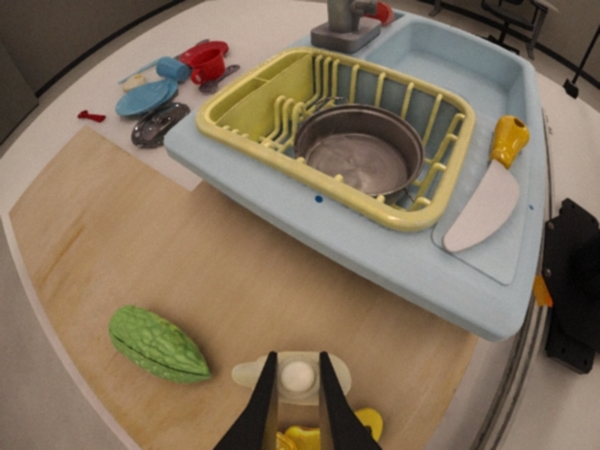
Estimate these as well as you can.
Operator: Of the two, the green bitter melon seen at 186,377 and the grey faucet seen at 351,23, which one is farther back?
Robot: grey faucet
Operator: Find the distance between the red mug seen at 205,67 and the camera. Give it in m. Digits only.
Robot: 0.365
Operator: Of the yellow dish rack seen at 262,112 and pixel 285,163, which one is farther from the camera?
Robot: yellow dish rack seen at 262,112
Operator: Which is nearer to us in this shot, pixel 33,377 or the knife seen at 505,144?
Robot: knife seen at 505,144
Operator: Checking: how far is pixel 537,384 from my camera right now, in m? Digits only.
Robot: 0.155
Operator: Could you tell me how far apart the knife seen at 505,144 and the grey faucet seen at 351,23 really are, in m? Digits only.
Robot: 0.183
